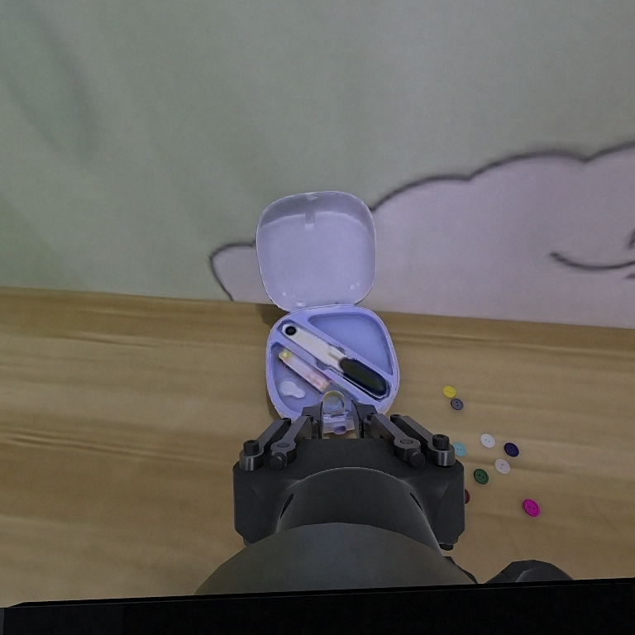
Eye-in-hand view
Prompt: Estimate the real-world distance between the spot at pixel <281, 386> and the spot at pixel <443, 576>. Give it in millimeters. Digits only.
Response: 222

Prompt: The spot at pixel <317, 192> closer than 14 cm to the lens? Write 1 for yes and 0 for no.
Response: 0

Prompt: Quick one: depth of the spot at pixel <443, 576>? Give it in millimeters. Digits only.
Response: 43

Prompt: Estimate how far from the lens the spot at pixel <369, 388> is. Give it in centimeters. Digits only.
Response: 24.4

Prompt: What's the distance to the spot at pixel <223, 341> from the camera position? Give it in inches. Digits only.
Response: 13.0

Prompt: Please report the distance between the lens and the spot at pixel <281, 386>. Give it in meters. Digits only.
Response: 0.258

